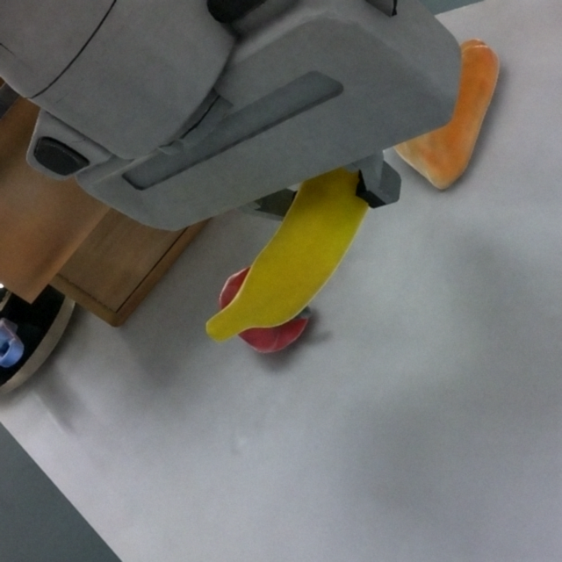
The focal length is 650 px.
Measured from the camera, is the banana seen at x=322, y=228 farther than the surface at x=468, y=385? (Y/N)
N.
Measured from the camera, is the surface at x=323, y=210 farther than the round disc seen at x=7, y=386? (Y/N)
N.
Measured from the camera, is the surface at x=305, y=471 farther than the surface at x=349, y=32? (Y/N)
Y.
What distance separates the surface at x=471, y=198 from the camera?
48.3 cm.
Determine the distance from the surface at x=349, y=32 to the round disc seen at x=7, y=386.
75.4 cm.
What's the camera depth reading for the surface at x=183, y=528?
49.5 cm.
